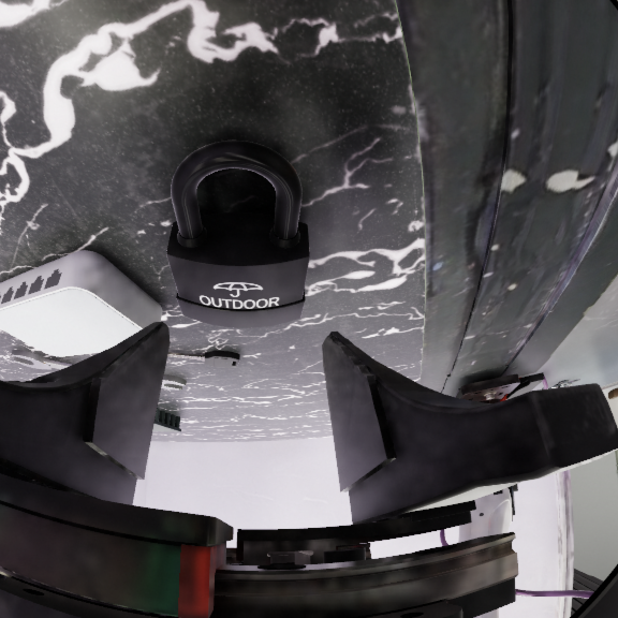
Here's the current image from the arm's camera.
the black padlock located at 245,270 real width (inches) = 2.0
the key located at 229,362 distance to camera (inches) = 10.7
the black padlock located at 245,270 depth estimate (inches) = 4.9
